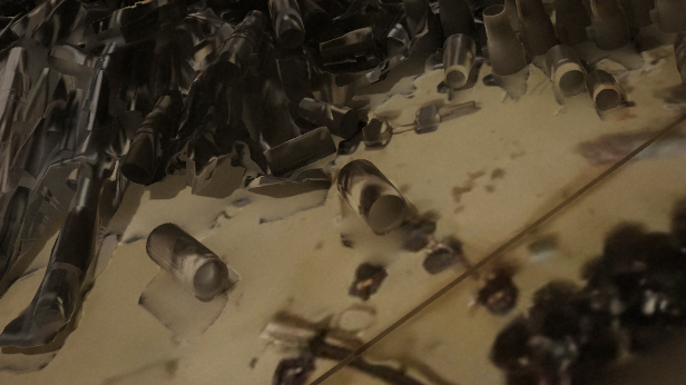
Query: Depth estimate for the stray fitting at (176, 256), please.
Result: approximately 93.2 cm
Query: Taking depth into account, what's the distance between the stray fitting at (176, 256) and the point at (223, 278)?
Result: approximately 3.3 cm
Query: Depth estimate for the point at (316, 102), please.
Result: approximately 104.3 cm
